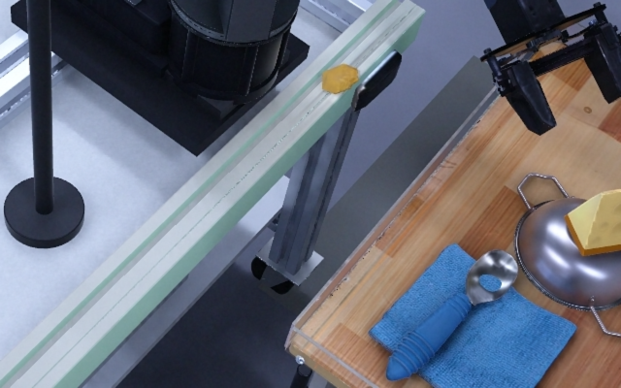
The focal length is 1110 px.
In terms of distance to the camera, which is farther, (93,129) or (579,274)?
(93,129)

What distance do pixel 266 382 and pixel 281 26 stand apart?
602mm

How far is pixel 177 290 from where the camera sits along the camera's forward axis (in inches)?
44.77

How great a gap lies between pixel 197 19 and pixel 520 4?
221 mm

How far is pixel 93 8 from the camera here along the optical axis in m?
0.842

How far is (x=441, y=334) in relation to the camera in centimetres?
74.1

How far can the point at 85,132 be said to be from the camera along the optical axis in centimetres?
87.4

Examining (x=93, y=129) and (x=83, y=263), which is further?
(x=93, y=129)

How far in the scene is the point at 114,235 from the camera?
0.825 meters

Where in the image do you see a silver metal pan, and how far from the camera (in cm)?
(546,237), 79.9 cm

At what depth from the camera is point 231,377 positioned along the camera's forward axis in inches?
50.44

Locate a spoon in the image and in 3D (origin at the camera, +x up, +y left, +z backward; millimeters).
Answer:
(439, 319), at (-84, -86, -746)

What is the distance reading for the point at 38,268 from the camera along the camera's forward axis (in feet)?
2.618

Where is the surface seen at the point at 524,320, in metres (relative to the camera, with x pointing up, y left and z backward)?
(-0.088, -0.149, -0.774)

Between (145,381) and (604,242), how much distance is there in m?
0.645

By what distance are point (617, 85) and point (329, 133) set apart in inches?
14.93

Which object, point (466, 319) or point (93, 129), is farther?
point (93, 129)

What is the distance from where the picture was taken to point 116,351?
108.2 centimetres

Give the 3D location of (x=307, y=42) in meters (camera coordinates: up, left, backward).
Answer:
(0.133, 0.003, -0.972)
